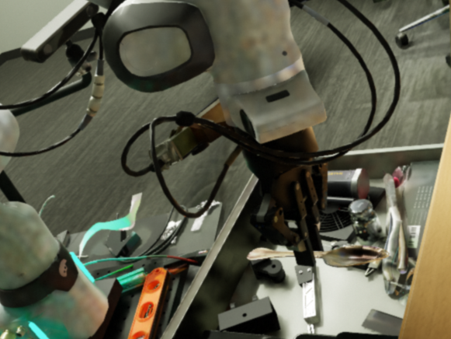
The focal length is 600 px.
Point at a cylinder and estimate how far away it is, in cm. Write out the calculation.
Location: (366, 221)
Edge pixels: (357, 199), (373, 244)
Apparent size = √((373 - 357)² + (244 - 199)²) = 48 px
True size ≈ 6.7 cm
Depth = focal length × true size / apparent size = 600 × 6.7 / 48 = 83.8 cm
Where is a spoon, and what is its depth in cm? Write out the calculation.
Location: (354, 252)
Edge pixels: (323, 261), (385, 249)
Apparent size = √((385 - 323)² + (261 - 249)²) = 63 px
True size ≈ 6.4 cm
Depth = focal length × true size / apparent size = 600 × 6.4 / 63 = 61.0 cm
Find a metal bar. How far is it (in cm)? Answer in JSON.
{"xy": [310, 292], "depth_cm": 82.5}
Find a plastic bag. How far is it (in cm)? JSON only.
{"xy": [403, 238], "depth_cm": 78.4}
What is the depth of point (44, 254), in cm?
89.0
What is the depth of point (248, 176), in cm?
264.0
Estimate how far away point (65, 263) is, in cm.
91.8
